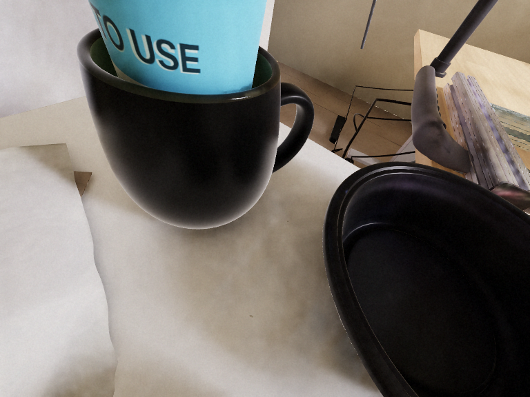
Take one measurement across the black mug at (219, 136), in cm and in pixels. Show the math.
True size ≈ 13.4 cm
Endpoints: (93, 122), (303, 146)
Size in the image = √((303 − 93)² + (146 − 122)²) = 211 px
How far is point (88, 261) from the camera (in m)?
0.129
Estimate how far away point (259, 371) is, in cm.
11.6
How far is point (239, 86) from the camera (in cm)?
8.7
